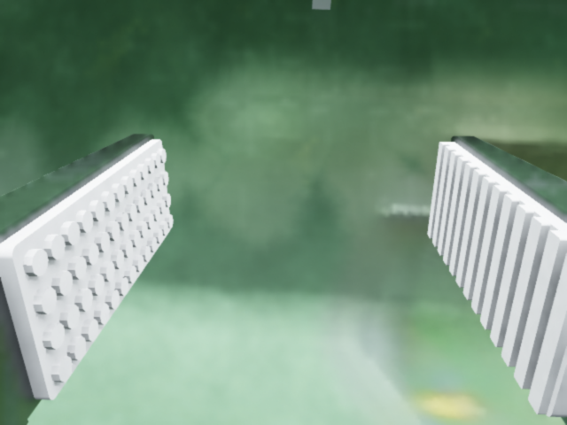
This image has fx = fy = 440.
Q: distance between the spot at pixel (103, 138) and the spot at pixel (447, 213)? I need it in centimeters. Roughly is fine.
99 cm.

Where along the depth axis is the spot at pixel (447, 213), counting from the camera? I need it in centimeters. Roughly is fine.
9 cm.

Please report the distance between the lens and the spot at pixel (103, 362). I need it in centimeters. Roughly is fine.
90 cm.

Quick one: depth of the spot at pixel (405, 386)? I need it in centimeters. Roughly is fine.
87 cm.

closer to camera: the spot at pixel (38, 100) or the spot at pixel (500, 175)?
The spot at pixel (500, 175).

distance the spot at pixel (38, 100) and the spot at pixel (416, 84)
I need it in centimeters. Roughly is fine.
83 cm.

